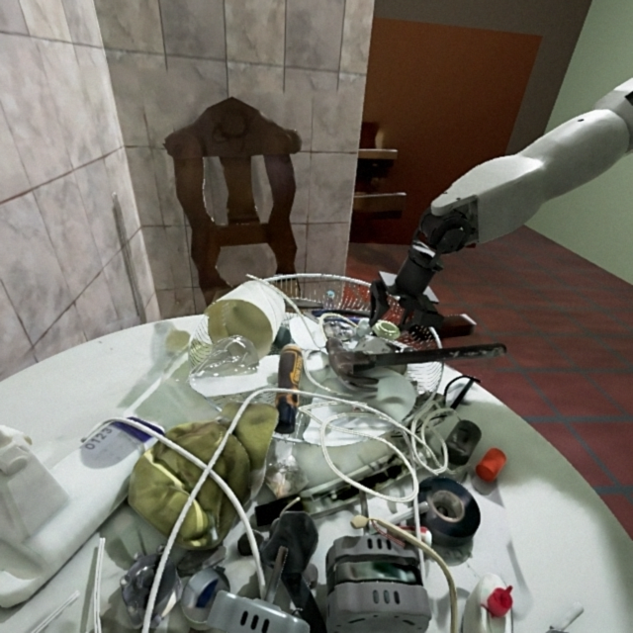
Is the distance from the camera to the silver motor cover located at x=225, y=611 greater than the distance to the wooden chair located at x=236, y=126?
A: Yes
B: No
B

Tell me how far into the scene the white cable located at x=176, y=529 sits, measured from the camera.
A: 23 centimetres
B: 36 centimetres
B

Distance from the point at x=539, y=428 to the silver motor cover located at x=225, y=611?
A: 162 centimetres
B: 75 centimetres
A

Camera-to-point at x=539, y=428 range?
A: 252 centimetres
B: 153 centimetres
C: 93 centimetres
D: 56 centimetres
B

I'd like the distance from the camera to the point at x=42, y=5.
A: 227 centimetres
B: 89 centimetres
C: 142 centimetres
B

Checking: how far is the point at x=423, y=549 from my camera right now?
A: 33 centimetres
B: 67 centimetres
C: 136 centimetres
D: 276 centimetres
A

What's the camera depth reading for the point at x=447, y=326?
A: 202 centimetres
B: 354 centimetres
A

